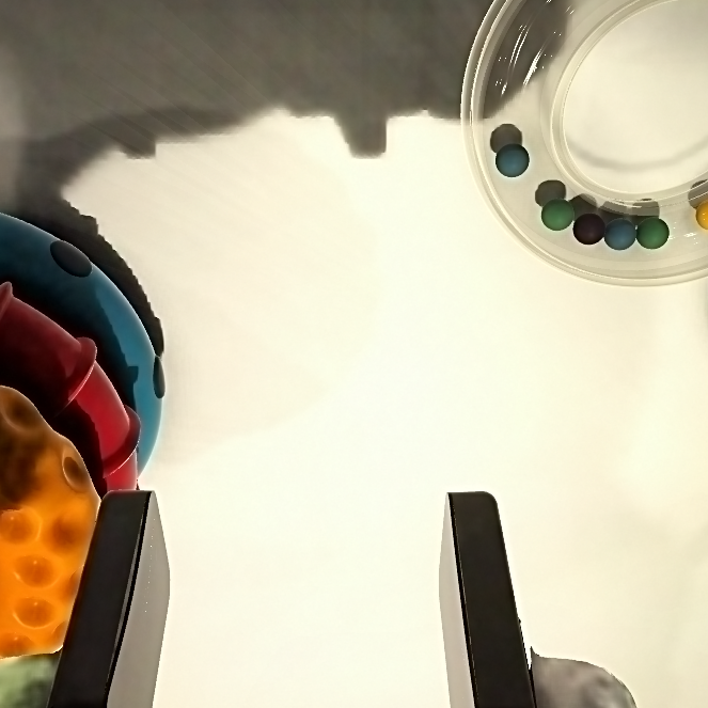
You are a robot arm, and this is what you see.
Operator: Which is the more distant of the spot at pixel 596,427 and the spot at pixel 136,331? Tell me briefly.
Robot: It would be the spot at pixel 596,427.
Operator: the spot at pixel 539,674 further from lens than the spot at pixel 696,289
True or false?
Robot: False
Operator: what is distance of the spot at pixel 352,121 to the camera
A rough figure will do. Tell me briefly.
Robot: 21 cm.
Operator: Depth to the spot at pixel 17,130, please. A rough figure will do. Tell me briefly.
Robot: Estimated at 21 cm.
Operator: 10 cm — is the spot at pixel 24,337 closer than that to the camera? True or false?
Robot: False
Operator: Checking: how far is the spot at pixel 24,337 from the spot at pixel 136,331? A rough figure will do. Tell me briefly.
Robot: I'd say 4 cm.
